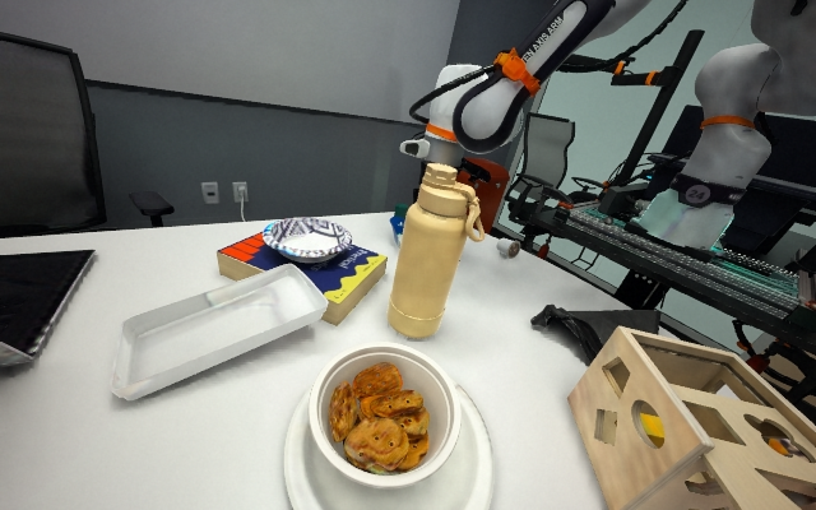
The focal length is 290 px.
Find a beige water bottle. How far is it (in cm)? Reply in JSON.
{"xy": [409, 313], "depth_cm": 44.0}
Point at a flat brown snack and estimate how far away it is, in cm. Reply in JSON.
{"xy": [372, 450], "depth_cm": 27.7}
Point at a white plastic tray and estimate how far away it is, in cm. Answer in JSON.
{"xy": [230, 329], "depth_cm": 38.3}
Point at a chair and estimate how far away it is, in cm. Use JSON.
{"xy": [547, 131], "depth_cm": 208.6}
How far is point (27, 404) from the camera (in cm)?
29.1
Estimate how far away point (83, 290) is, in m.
0.429
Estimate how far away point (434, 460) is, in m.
0.258
